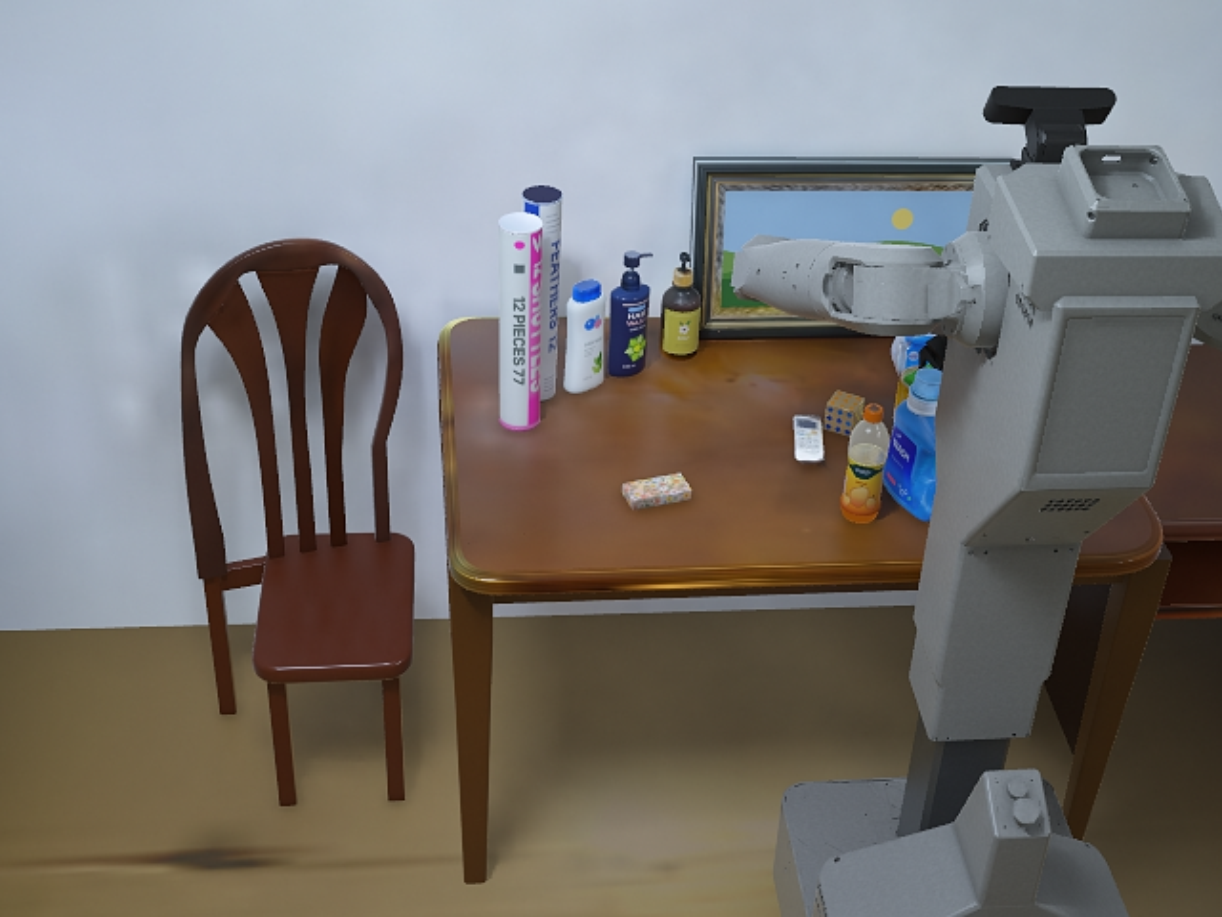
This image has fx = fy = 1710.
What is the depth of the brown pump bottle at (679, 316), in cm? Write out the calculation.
Actual size ≈ 21.2 cm
Endpoints: (677, 360), (684, 252)
Size in the image = √((684 - 677)² + (360 - 252)²) = 108 px
Depth = focal length · actual size / size in the image = 1710 · 21.2 / 108 = 335.7 cm
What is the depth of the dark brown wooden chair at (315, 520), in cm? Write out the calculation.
Actual size ≈ 36.6 cm
Endpoints: (191, 527), (389, 516)
Size in the image = √((389 - 191)² + (527 - 516)²) = 198 px
Depth = focal length · actual size / size in the image = 1710 · 36.6 / 198 = 316.1 cm
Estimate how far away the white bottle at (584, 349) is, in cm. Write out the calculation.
Actual size ≈ 21.2 cm
Endpoints: (582, 391), (588, 279)
Size in the image = √((588 - 582)² + (391 - 279)²) = 112 px
Depth = focal length · actual size / size in the image = 1710 · 21.2 / 112 = 323.7 cm
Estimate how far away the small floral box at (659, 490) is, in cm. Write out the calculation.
Actual size ≈ 11.2 cm
Endpoints: (624, 497), (688, 485)
Size in the image = √((688 - 624)² + (497 - 485)²) = 65 px
Depth = focal length · actual size / size in the image = 1710 · 11.2 / 65 = 294.6 cm
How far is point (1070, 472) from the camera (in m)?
2.177
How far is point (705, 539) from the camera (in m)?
2.767
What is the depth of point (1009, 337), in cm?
220.4
